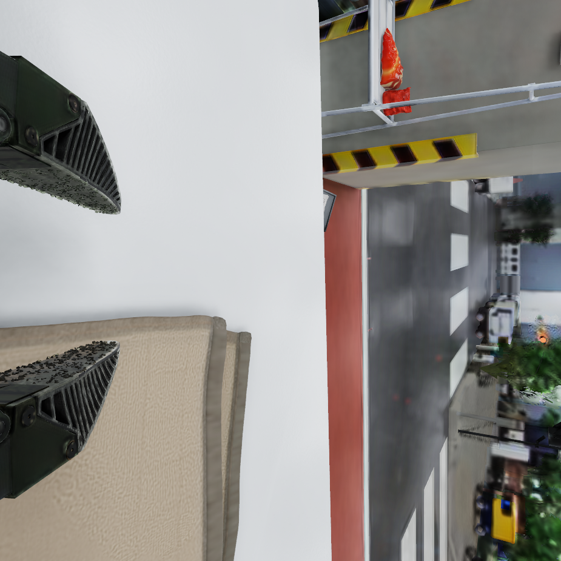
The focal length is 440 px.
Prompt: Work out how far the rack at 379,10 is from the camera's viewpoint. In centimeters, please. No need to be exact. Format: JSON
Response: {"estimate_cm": 169}

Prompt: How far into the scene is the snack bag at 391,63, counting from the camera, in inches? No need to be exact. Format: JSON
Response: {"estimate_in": 67}

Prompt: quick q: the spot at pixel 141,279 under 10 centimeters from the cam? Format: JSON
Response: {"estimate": false}

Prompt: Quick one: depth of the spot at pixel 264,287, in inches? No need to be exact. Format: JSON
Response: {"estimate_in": 15}

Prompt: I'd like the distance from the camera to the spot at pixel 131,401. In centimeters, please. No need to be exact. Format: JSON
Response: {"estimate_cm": 26}

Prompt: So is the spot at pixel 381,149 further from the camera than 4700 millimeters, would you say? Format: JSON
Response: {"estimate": false}

